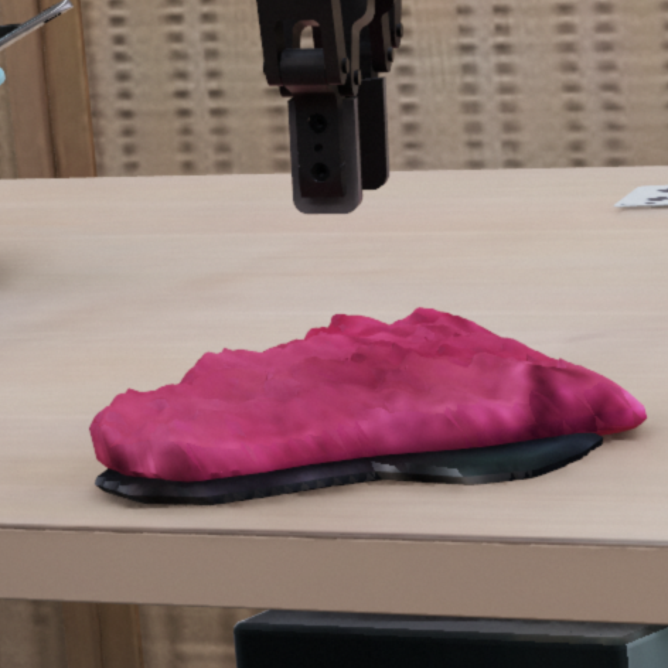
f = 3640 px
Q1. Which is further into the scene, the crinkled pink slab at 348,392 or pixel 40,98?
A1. Pixel 40,98.

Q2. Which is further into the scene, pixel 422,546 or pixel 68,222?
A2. Pixel 68,222.

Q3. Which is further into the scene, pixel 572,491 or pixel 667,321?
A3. Pixel 667,321.

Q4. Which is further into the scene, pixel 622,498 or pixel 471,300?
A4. Pixel 471,300.

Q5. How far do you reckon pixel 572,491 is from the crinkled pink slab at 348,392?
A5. Approximately 0.09 m.

